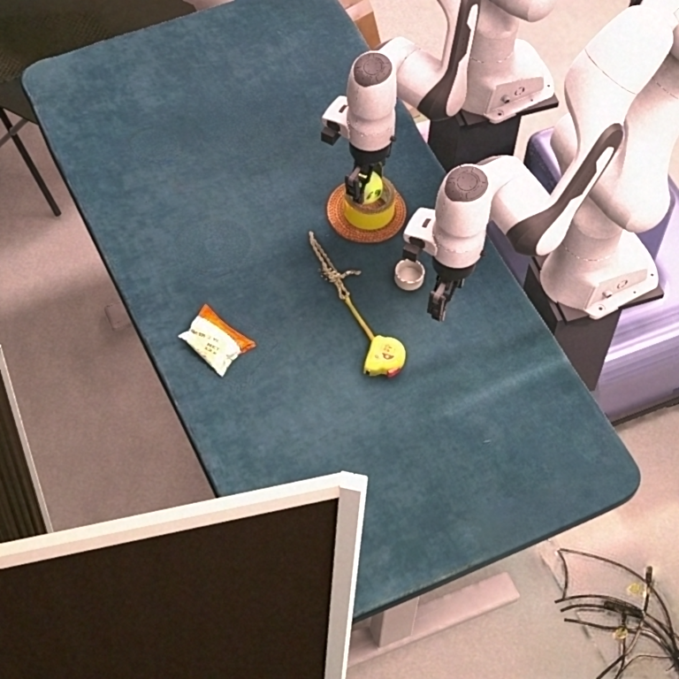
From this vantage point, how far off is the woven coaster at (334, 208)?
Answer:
Looks like 3.05 m.
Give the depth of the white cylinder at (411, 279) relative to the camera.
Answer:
I'd say 2.97 m.
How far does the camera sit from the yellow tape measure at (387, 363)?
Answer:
Approximately 2.83 m.
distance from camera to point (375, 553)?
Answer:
It's roughly 2.67 m from the lens.
